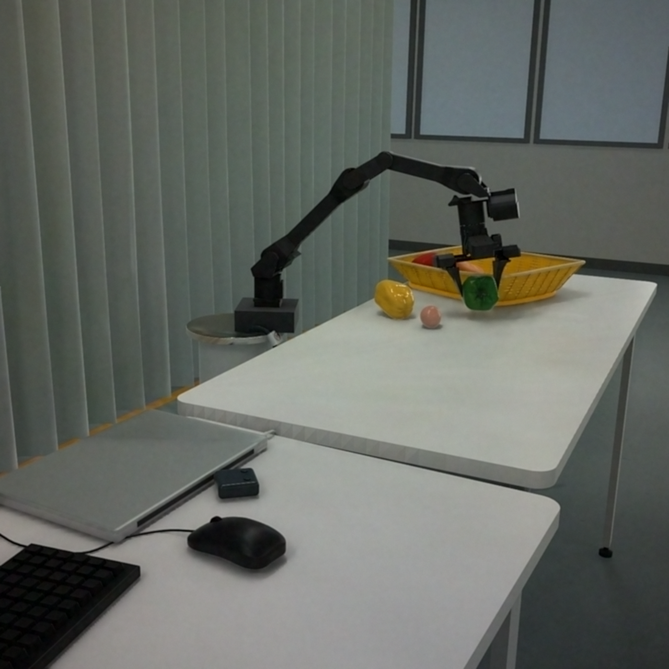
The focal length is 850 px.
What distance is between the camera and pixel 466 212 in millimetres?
1848

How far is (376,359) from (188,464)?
547 mm

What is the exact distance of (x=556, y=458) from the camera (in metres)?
1.152

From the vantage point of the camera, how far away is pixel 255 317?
1.981 m

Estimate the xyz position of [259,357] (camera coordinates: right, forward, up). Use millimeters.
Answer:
(-139, 1573, -43)

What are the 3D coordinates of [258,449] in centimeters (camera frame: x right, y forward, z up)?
(-10.6, 119.3, -16.1)

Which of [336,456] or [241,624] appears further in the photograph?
[336,456]

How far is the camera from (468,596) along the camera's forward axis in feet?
2.823

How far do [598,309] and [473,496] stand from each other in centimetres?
106.2

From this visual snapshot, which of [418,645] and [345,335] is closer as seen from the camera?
[418,645]

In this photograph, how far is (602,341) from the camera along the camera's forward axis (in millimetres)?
1733

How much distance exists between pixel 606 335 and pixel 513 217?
318 mm

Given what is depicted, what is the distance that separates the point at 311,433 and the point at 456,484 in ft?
0.786

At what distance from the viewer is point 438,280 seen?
210.6 centimetres

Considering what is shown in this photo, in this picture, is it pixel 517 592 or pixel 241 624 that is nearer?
pixel 241 624

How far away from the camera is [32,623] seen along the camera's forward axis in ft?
2.512

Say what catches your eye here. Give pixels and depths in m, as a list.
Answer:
- yellow pepper (396, 295): 1.860 m
- small dark box (237, 477): 1.072 m
- green pepper (483, 293): 1.865 m
- computer mouse (260, 544): 0.894 m
- silver laptop (78, 494): 1.024 m

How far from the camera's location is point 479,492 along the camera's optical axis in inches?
42.99
